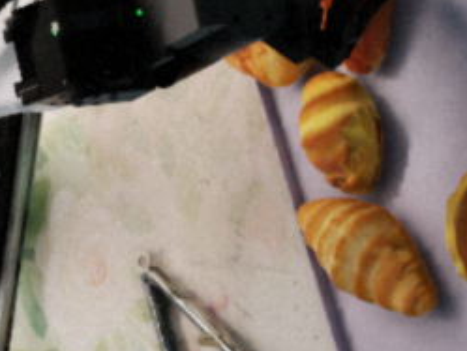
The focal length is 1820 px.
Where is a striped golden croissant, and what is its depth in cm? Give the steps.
Pixel: (362, 235)
Opposite edges: (332, 280), (406, 231)
Apparent span = sqrt((406 - 332)^2 + (280 - 231)^2) = 89 px
Real span ≈ 6.9 cm
Distance = focal length * real span / apparent span = 1820 * 6.9 / 89 = 141.1 cm
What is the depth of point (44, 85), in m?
1.222
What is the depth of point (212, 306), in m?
1.564
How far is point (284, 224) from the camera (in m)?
1.497
